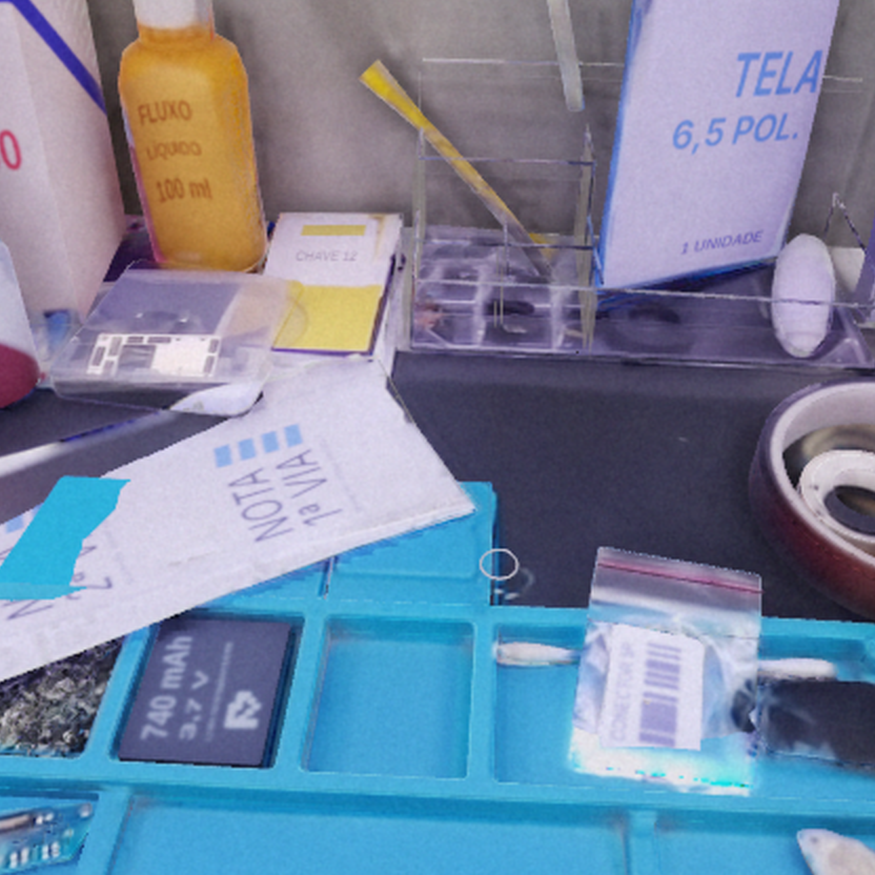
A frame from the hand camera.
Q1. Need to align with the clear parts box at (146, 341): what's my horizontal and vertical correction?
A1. Left by 110 millimetres, up by 10 millimetres

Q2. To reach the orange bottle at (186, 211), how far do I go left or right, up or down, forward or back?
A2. Left by 104 millimetres, up by 49 millimetres, forward by 267 millimetres

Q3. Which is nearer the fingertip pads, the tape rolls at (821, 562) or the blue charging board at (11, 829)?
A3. The blue charging board

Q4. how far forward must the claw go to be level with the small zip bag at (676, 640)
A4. 129 millimetres

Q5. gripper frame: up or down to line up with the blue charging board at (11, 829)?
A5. Down

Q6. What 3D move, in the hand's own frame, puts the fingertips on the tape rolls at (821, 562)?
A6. Right by 90 millimetres, down by 32 millimetres, forward by 156 millimetres

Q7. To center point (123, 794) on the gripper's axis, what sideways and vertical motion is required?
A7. Left by 76 millimetres, down by 57 millimetres

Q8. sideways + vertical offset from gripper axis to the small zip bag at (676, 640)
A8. Right by 47 millimetres, down by 40 millimetres

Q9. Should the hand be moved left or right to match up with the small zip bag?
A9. Right

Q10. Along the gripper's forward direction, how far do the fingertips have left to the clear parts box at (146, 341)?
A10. 234 millimetres

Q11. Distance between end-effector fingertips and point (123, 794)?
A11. 134 millimetres

